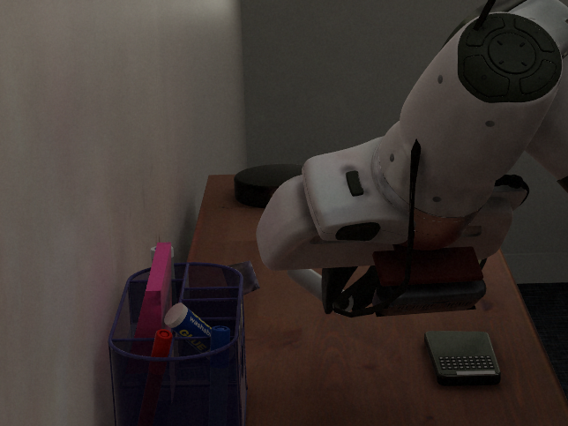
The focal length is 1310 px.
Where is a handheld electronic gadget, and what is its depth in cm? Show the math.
Pixel: (451, 366)
Edge pixels: (429, 358), (496, 358)
Apparent size = 496 - 429 = 67 px
Physical size ≈ 5.9 cm
Distance from the camera = focal length × physical size / apparent size = 1310 × 5.9 / 67 = 115.4 cm
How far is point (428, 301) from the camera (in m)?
0.985
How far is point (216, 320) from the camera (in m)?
1.063
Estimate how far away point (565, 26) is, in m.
0.916
